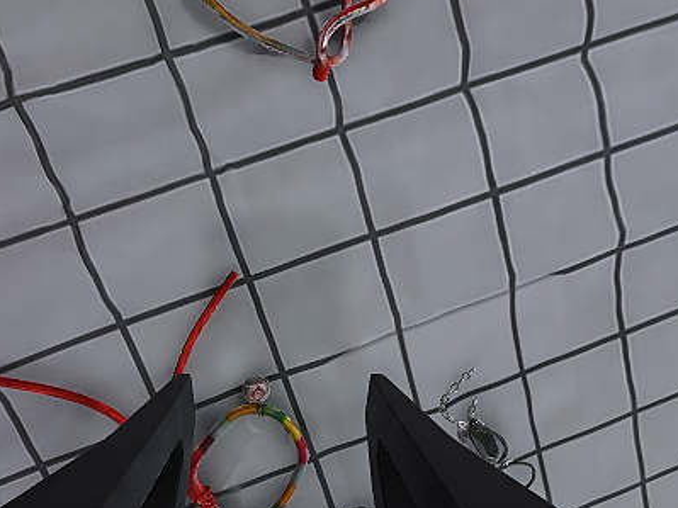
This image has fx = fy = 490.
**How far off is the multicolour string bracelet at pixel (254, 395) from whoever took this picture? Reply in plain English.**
The camera's distance to the multicolour string bracelet at pixel (254, 395) comes out to 0.171 m.

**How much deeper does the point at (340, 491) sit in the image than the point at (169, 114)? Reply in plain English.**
Taking the point at (169, 114) as the reference, the point at (340, 491) is farther away by 0.034 m.

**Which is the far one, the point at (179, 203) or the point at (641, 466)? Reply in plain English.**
As for the point at (179, 203) and the point at (641, 466), the farther away is the point at (641, 466).

